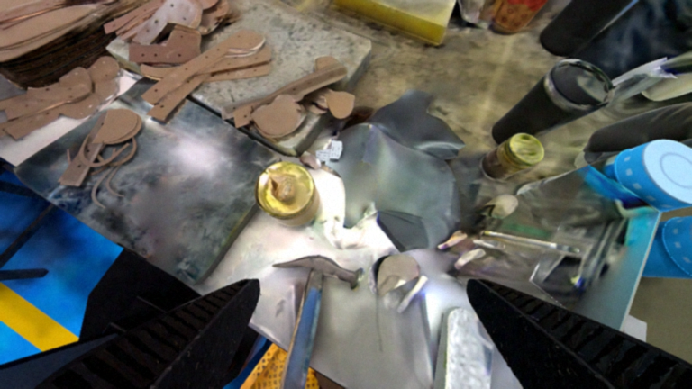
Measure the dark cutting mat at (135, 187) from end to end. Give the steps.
Actual size ≈ 26.0 cm
Edge pixels: (104, 237), (192, 101)
Apparent size = √((192 − 104)² + (237 − 101)²) = 162 px
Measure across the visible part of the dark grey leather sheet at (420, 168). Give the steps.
Actual size ≈ 25.6 cm
Edge pixels: (345, 216), (463, 142)
Apparent size = √((463 − 345)² + (216 − 142)²) = 139 px
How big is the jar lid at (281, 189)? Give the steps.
Actual size ≈ 8.5 cm
Edge pixels: (254, 189), (314, 189)
Apparent size = 314 − 254 = 60 px
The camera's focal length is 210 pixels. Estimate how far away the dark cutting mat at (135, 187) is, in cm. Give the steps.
Distance from the camera = focal length × actual size / apparent size = 210 × 26.0 / 162 = 33.7 cm
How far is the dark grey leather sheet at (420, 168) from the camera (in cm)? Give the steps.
Distance from the camera = focal length × actual size / apparent size = 210 × 25.6 / 139 = 38.7 cm
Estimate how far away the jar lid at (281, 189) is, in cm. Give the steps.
Distance from the camera = focal length × actual size / apparent size = 210 × 8.5 / 60 = 29.8 cm
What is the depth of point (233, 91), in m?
0.399
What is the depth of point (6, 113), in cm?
39.8
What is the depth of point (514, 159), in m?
0.345
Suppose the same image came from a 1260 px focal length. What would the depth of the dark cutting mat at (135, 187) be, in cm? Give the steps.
Distance from the camera = focal length × actual size / apparent size = 1260 × 26.0 / 162 = 202.2 cm
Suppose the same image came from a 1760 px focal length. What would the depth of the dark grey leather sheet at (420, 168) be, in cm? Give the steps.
Distance from the camera = focal length × actual size / apparent size = 1760 × 25.6 / 139 = 324.1 cm
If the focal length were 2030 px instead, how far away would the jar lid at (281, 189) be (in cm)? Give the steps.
Distance from the camera = focal length × actual size / apparent size = 2030 × 8.5 / 60 = 287.6 cm
